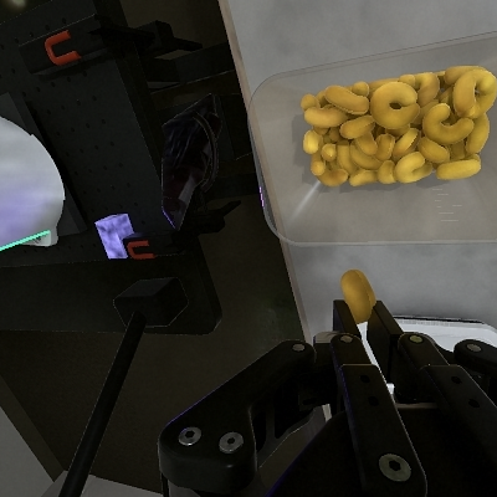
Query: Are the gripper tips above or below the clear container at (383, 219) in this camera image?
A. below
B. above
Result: A
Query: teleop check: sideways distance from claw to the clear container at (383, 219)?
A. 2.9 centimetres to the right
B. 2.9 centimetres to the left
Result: A
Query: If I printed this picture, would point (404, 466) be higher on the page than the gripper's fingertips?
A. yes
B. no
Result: B
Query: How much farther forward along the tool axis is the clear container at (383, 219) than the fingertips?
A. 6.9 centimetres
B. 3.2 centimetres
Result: A
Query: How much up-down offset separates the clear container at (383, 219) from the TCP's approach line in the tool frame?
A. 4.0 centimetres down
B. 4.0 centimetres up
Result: B
